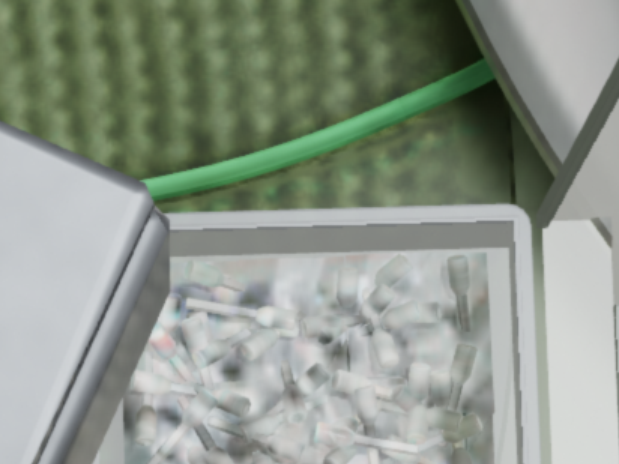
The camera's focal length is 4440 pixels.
[request] Along the viewing direction, how far away is the long green wire seen at (448, 89)? (in mm) Just the number.
[reply] 589
[request] How far away from the viewer does the white terminal seen at (341, 442) sit? (in mm) Just the number.
[reply] 570
[request] what is distance of the spot at pixel (452, 48) to the camera
(in mm) Just the number.
[reply] 595
